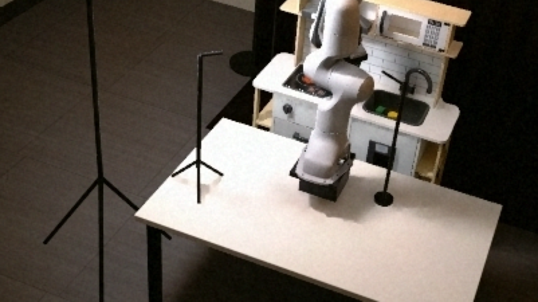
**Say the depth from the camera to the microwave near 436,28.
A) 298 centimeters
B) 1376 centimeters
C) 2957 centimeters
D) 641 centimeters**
A

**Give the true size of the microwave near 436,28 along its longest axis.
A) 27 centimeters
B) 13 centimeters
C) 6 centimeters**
A

